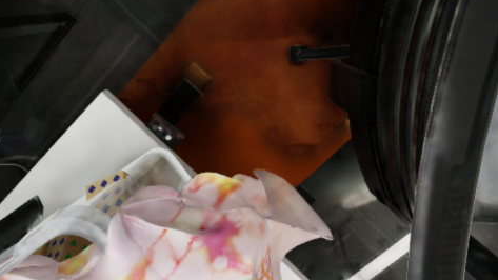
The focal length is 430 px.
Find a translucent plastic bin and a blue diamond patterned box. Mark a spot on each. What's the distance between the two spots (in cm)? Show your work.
Translucent plastic bin: at (6, 240), depth ≈ 43.4 cm
Blue diamond patterned box: at (94, 192), depth ≈ 51.2 cm
Gap across the image ≈ 7.5 cm
Depth gap = 51.2 − 43.4 = 7.8 cm
Distance = √(gap across the image² + depth gap²) = √(7.5² + 7.8²) = 10.8 cm
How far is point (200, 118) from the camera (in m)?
1.338
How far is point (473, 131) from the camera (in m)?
0.194
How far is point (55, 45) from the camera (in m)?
1.264
